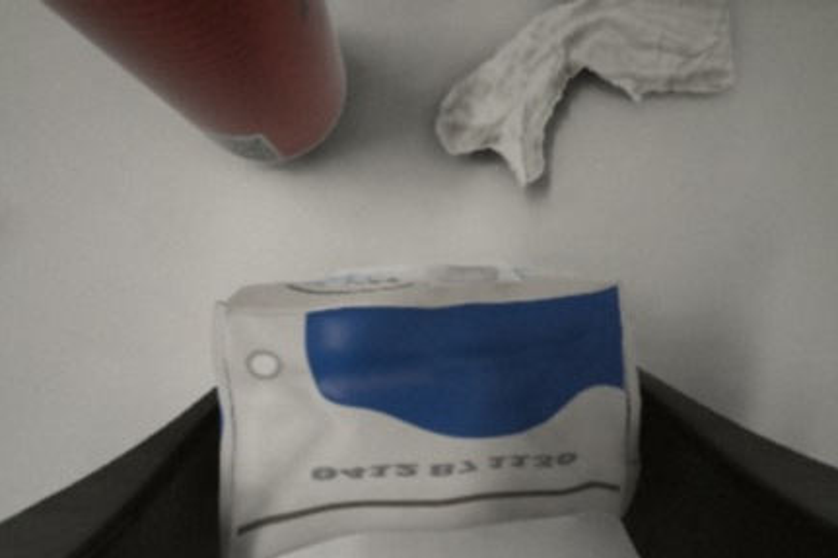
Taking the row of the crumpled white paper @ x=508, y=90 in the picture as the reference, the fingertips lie below it.
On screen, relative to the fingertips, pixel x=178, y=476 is lower.
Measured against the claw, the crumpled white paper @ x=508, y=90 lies right.
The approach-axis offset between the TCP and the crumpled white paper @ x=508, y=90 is 9.5 cm.
